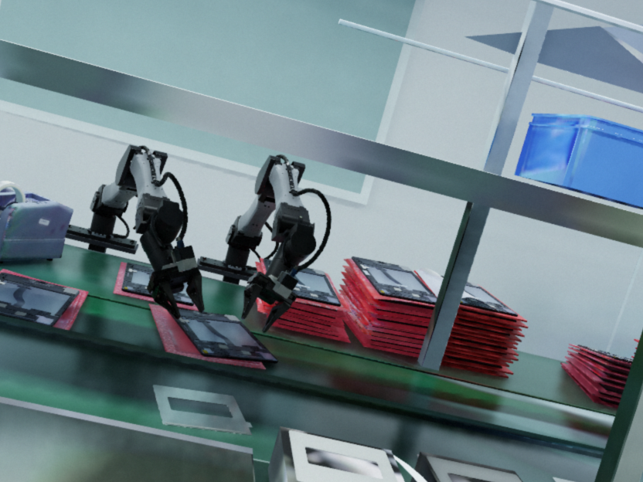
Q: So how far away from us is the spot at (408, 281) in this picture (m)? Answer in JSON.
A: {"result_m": 2.02}
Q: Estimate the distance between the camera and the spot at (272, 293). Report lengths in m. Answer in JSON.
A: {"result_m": 1.71}
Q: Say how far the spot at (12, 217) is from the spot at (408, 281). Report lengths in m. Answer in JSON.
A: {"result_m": 0.94}
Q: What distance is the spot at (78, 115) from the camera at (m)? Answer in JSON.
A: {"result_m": 2.88}
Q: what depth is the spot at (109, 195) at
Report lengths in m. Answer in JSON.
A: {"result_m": 2.10}
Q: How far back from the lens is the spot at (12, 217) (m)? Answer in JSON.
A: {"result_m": 1.73}
